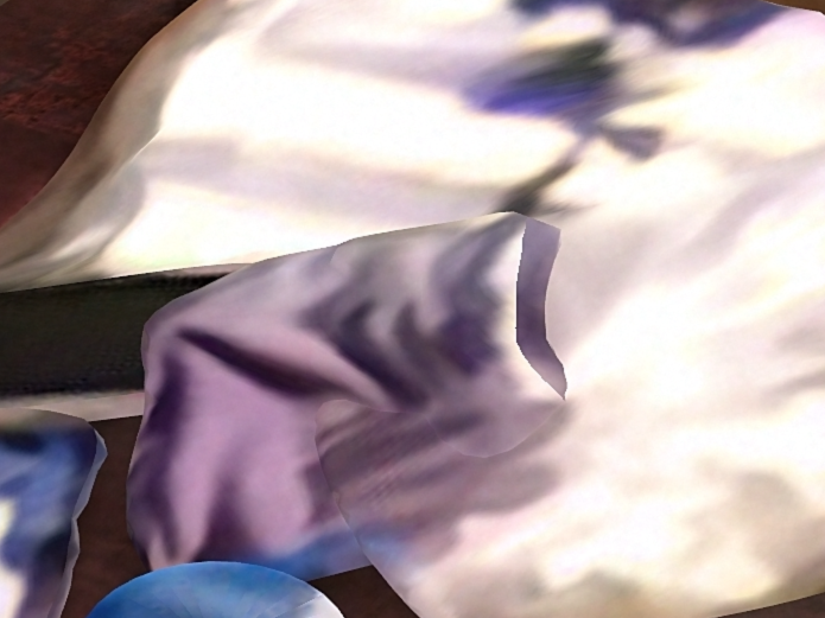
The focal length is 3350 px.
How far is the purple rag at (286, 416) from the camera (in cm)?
108.8
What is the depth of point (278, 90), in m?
1.228
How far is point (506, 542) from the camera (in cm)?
102.8
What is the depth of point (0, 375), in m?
1.129
